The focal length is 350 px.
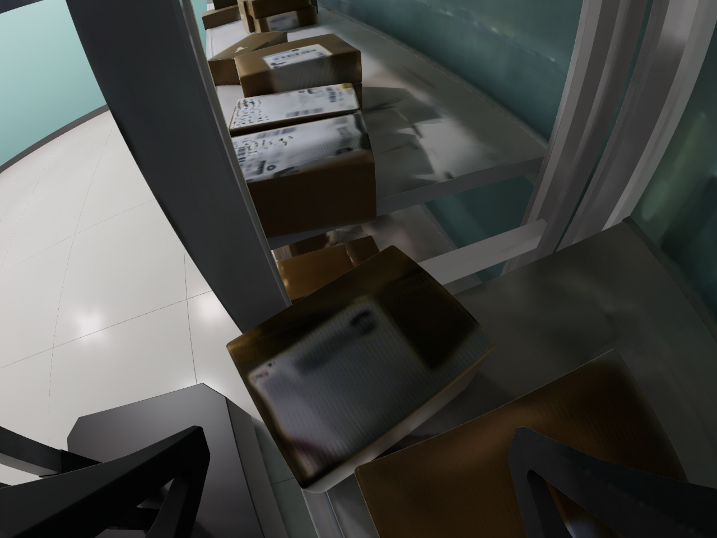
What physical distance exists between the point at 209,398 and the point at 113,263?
3.704 feet

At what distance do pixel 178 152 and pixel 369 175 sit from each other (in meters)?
0.180

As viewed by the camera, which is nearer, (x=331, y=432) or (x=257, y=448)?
(x=331, y=432)

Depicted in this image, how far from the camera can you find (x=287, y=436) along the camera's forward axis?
0.145 metres

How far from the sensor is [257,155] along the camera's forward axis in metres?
0.278

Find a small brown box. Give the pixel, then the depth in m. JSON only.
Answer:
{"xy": [312, 365], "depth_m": 0.166}

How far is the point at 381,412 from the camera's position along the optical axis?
151mm

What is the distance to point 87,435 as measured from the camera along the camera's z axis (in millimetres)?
769

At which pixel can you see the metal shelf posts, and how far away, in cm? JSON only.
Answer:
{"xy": [125, 46], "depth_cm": 7.5}

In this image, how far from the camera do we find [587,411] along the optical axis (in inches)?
4.81

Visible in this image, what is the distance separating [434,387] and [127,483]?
13.2cm

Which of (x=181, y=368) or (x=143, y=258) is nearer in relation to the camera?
(x=181, y=368)

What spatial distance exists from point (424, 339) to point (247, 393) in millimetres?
1095

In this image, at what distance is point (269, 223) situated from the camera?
29.6 cm

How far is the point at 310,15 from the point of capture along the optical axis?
2.460ft

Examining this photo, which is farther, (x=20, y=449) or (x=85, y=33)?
(x=20, y=449)

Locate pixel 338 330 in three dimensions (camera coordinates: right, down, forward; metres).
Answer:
(-0.010, 0.031, 0.177)

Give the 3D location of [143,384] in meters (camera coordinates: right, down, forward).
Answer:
(-0.818, 0.441, 1.126)

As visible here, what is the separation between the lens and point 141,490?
0.060 metres
